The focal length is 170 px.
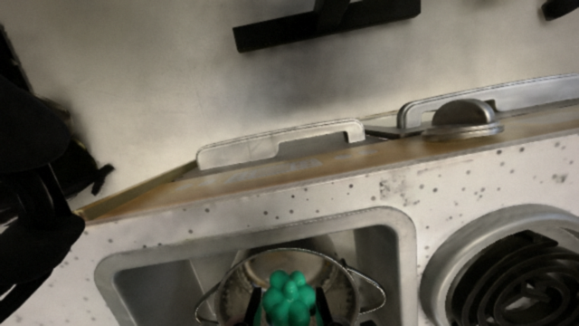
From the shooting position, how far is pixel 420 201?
0.411 ft

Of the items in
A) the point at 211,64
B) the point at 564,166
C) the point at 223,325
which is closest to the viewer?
the point at 564,166

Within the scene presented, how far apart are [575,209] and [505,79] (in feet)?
2.73

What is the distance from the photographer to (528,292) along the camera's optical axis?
0.13 meters

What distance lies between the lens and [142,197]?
0.18 metres

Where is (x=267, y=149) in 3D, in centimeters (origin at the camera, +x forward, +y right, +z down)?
(24.7, -3.1, -1.9)

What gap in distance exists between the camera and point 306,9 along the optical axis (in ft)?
1.88

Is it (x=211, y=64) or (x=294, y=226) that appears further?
(x=211, y=64)

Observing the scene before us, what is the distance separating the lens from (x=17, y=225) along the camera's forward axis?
49 mm

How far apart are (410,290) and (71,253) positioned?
0.27 m

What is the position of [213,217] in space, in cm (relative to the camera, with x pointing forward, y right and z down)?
(12.7, -5.6, 4.0)

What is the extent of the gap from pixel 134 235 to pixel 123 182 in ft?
2.68

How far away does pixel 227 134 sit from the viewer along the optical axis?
2.207 feet

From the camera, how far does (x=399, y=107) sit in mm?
652

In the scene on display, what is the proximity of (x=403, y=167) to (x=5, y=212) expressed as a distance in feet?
3.06

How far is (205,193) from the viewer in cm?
15.4

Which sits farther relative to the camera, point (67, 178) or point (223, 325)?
point (67, 178)

